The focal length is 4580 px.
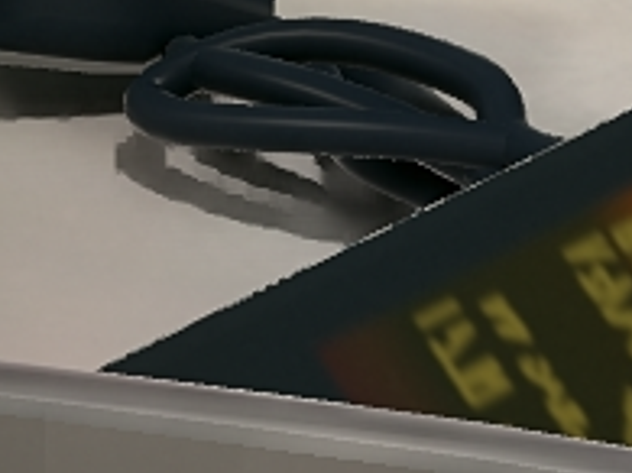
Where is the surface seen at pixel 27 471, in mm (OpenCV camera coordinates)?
(-15, 12, 237)

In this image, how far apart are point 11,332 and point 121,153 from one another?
1.73 inches

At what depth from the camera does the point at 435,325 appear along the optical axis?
417mm

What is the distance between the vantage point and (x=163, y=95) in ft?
1.75

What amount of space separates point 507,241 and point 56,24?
0.13 metres

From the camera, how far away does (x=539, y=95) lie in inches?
21.96

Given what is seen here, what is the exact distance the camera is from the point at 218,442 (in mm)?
233

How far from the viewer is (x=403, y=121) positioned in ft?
1.68

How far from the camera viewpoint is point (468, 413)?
414 millimetres

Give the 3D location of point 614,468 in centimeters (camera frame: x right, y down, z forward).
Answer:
(1.5, 1.2, 22.8)

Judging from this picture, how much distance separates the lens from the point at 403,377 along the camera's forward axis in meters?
0.41

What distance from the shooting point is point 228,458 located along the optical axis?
0.23 m

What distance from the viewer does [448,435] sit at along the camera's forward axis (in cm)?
23.1

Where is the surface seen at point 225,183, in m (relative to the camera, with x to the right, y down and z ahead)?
(-0.011, -0.006, 0.540)
